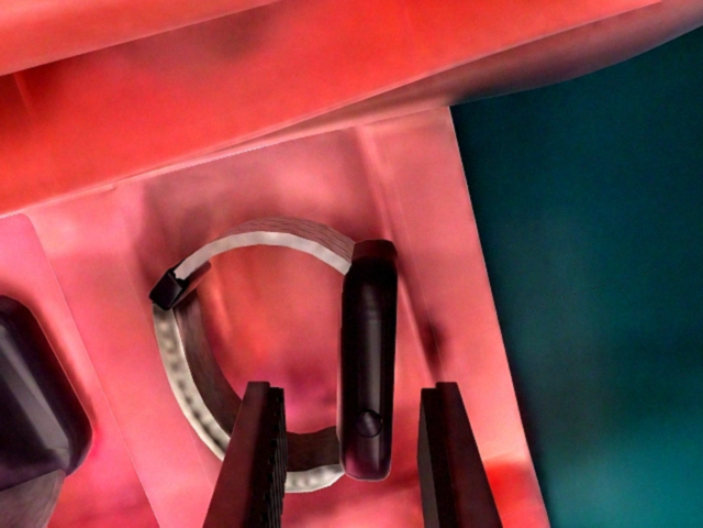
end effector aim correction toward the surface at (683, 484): 0.11 m right, 0.07 m down
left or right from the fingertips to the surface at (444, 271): Right
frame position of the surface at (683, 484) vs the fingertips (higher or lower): Lower
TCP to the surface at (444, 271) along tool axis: 0.03 m
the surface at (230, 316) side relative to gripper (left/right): Left
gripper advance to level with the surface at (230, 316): 0.04 m
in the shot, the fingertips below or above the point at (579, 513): Above
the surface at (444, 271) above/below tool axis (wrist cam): 0.02 m up
